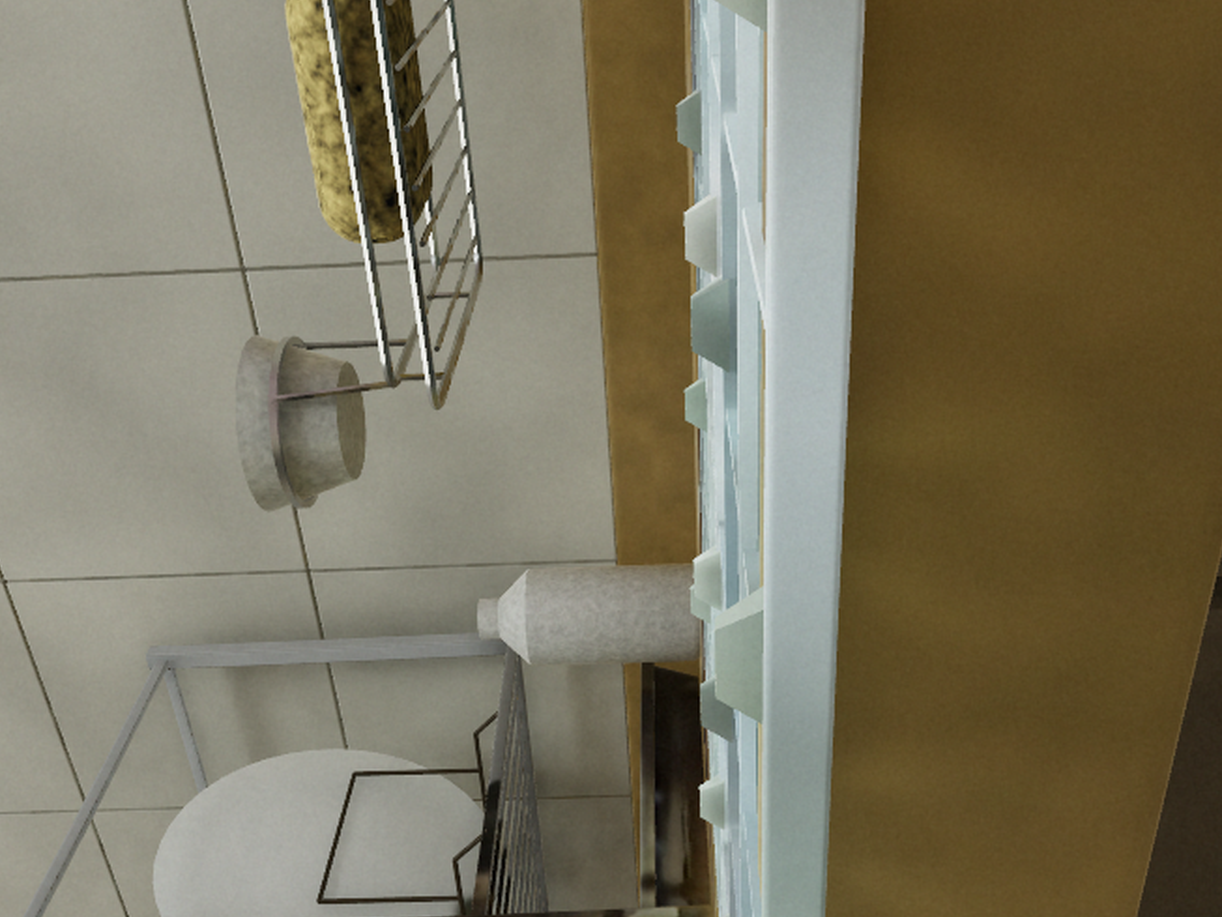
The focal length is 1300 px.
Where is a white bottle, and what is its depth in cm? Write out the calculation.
Location: (551, 607)
Opposite edges: (597, 567), (600, 664)
Apparent size = sqrt((600 - 597)^2 + (664 - 567)^2) = 97 px
Real size ≈ 5.6 cm
Distance = focal length * real size / apparent size = 1300 * 5.6 / 97 = 75.1 cm
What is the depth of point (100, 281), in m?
0.73
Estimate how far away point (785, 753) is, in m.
0.10
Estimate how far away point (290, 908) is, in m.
0.71
